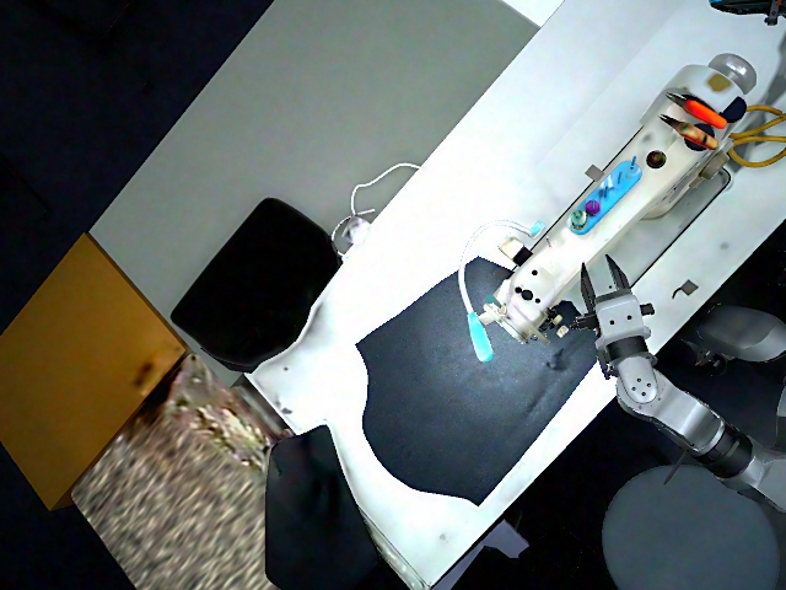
Prompt: From end to end, how long is the black rounded slab near (263, 273)?
A) 16.9 cm B) 50.4 cm C) 35.0 cm D) 24.3 cm
Response: C

Prompt: Would you mind estimating how wide the black rounded slab near (263, 273) is?
A) 23.6 cm B) 85.7 cm C) 163.2 cm D) 45.0 cm
Response: A

Prompt: Given the blue bobbin rack near (623, 181) and the black rounded slab near (263, 273), return the one farther from the camera.
A) the blue bobbin rack B) the black rounded slab
Response: B

